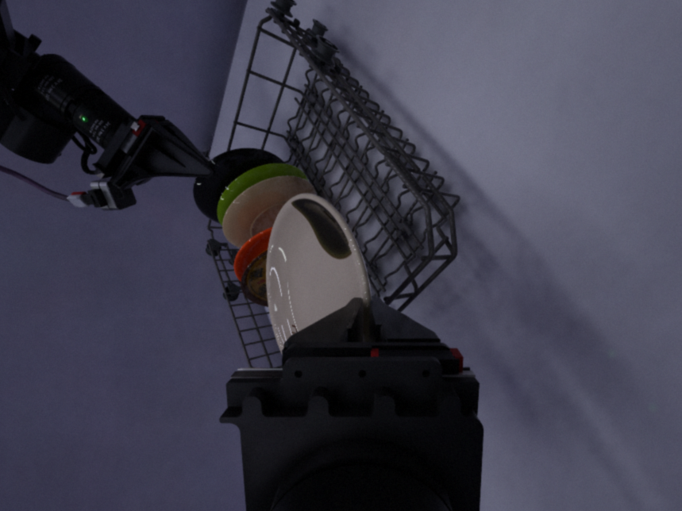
<question>Along the approach axis, how far is the grey wire dish rack @ (x=321, y=45) ahead of the jaws?</question>
<answer>17.7 cm</answer>
<question>Tell me which way, left or right, the TCP should go for the grey wire dish rack @ (x=321, y=45).</question>
<answer>left</answer>
<question>For pointing straight at the grey wire dish rack @ (x=321, y=45), is the needed shift up or down in the camera frame?</question>
<answer>up</answer>
